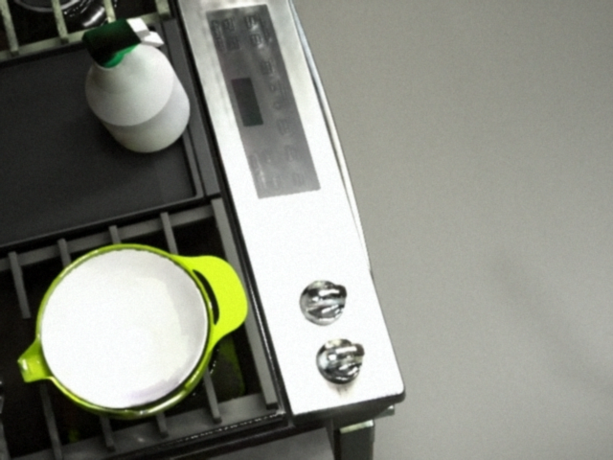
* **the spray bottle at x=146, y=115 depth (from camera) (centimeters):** 210
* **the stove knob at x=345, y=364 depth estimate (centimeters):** 211
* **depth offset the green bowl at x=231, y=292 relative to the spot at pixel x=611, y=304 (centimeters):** -108
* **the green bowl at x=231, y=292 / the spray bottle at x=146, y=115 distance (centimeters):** 22
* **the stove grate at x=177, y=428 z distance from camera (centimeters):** 208
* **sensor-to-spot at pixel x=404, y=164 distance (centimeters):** 321
